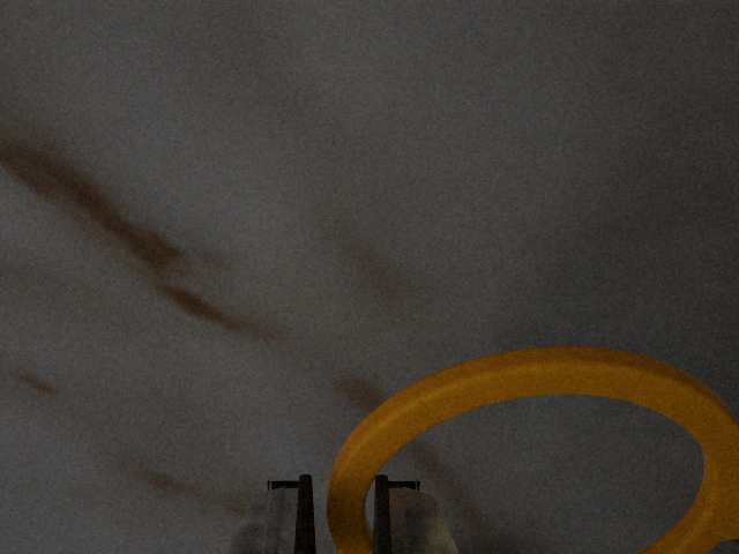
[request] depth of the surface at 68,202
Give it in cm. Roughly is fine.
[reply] 13
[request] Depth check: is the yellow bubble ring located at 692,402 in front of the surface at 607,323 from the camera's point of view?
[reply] Yes
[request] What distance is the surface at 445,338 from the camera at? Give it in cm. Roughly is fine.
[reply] 16
